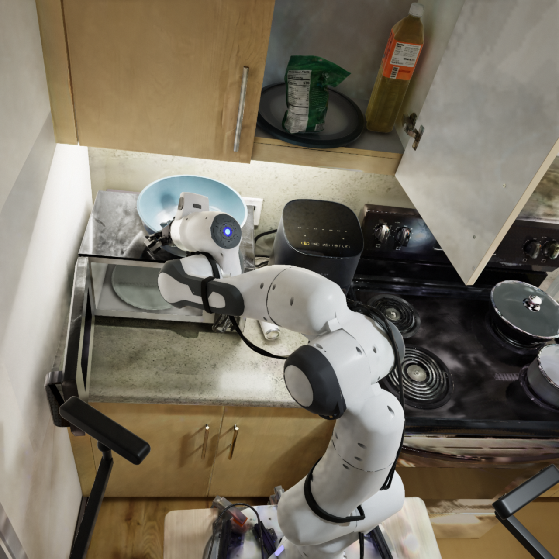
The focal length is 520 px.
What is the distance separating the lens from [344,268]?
1596 mm

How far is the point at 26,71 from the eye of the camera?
3.189 ft

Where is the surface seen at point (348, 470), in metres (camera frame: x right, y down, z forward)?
(0.112, 0.310, 0.846)

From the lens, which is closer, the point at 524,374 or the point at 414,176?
the point at 414,176

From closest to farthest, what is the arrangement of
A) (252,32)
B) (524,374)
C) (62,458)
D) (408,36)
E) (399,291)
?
(252,32), (408,36), (62,458), (524,374), (399,291)

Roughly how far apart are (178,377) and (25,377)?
1.534ft

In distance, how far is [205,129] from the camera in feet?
3.970

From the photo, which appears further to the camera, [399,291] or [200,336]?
[399,291]

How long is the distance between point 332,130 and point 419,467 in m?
1.082

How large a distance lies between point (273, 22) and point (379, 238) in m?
0.727

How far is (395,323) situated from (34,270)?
1.105 metres

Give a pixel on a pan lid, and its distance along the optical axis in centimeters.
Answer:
(518, 308), 175.8 centimeters

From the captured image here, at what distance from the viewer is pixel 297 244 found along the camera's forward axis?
61.41 inches

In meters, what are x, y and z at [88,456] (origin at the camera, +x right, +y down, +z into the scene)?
(-0.633, 0.587, 1.730)

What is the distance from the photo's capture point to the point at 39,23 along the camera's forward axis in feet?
3.342

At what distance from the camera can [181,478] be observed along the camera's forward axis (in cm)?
190.3

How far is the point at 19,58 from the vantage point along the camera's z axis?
0.932 metres

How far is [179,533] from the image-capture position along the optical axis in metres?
1.250
